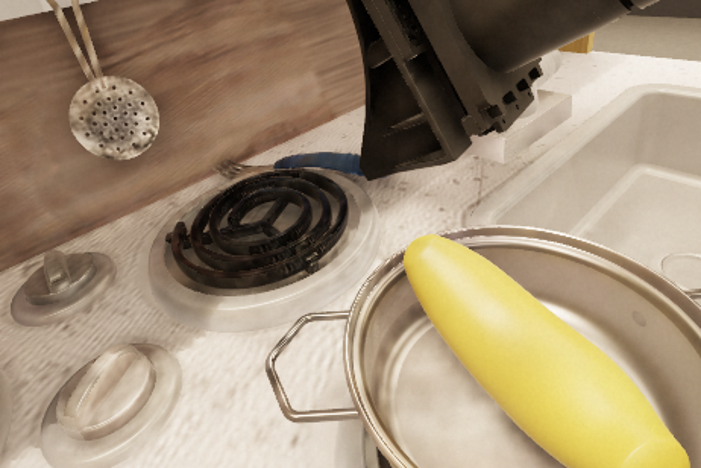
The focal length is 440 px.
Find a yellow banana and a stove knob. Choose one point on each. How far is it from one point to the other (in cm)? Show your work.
Yellow banana: pixel (575, 403), depth ≈ 10.4 cm
Stove knob: pixel (46, 289), depth ≈ 23.0 cm
Gap across the image ≈ 20.7 cm
Depth gap = 23.0 - 10.4 = 12.6 cm
Total distance = sqrt(gap across the image^2 + depth gap^2) = sqrt(20.7^2 + 12.6^2) = 24.2 cm
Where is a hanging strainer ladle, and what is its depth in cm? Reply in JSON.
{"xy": [103, 93], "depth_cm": 25.0}
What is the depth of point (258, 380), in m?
0.178
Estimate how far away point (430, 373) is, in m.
0.147
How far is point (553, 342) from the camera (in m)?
0.117
